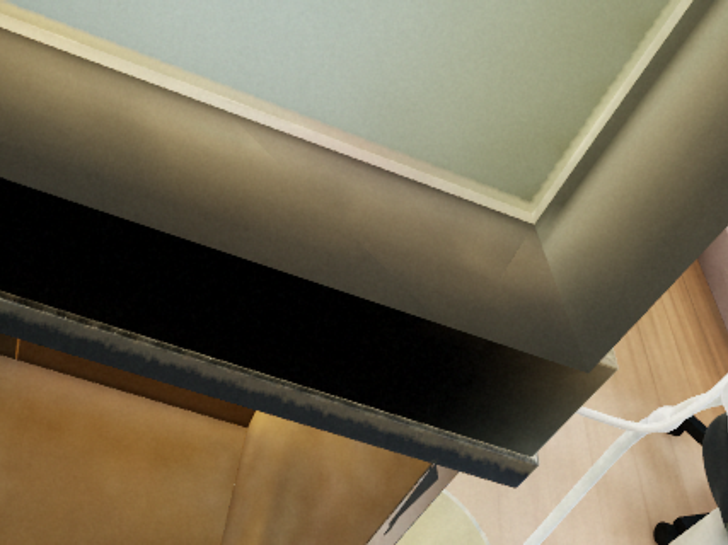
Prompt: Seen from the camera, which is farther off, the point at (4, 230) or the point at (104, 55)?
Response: point at (4, 230)

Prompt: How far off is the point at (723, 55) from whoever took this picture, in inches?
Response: 9.9

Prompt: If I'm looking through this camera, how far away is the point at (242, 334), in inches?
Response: 14.3

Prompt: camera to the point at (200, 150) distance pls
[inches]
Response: 11.4

